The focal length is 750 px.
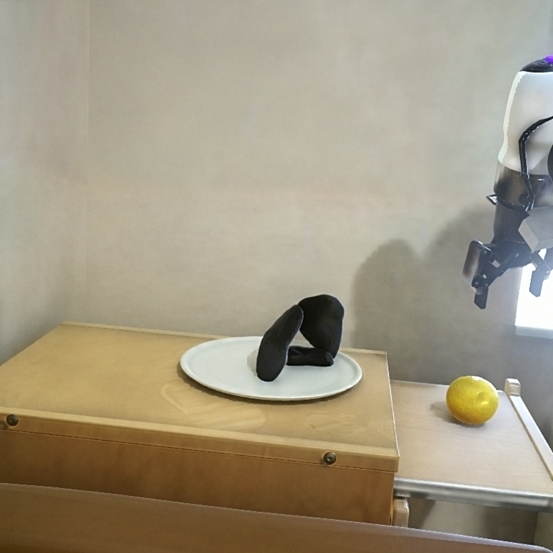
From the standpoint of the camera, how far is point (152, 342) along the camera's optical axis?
1214mm

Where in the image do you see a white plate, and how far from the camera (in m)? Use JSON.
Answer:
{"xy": [233, 373], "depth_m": 1.077}

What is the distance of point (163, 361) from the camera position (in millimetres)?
1129

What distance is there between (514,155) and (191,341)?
0.585 meters

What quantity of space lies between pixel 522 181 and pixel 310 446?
16.86 inches

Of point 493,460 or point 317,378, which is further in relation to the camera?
point 317,378

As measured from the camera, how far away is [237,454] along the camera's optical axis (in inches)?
34.66

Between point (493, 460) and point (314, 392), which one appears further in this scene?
point (314, 392)

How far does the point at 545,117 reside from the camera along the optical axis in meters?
0.905

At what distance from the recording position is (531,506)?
87.8 cm

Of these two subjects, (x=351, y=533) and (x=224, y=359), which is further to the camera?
(x=224, y=359)

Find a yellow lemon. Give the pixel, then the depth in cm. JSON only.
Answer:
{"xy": [469, 397], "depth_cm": 103.9}

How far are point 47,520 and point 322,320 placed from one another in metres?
0.496

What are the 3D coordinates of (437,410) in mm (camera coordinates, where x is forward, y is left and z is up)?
(1110, -238, -199)

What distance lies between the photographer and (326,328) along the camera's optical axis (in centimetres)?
111.1

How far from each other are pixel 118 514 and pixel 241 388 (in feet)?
0.980

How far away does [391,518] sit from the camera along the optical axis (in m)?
0.897

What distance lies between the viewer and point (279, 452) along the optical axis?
874 mm

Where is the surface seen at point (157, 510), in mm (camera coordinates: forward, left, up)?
(771, 123, -241)
